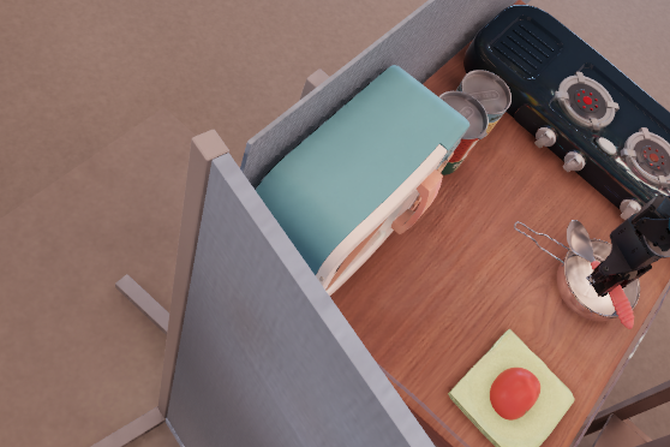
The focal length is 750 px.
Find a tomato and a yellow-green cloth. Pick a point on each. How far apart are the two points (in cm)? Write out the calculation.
Tomato: pixel (510, 393), depth ~ 75.6 cm
Yellow-green cloth: pixel (515, 445), depth ~ 75.4 cm
Difference across the image ~ 5.2 cm
Depth difference = 75.6 - 75.4 = 0.2 cm
Straight-line distance = sqrt(difference across the image**2 + depth difference**2) = sqrt(5.2**2 + 0.2**2) = 5.2 cm
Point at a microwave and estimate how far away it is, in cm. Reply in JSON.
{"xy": [351, 202], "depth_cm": 65.8}
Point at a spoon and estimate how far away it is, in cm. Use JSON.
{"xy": [582, 246], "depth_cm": 85.8}
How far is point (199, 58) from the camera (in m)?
1.754
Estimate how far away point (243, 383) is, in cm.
81.4
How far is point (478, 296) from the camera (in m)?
0.833
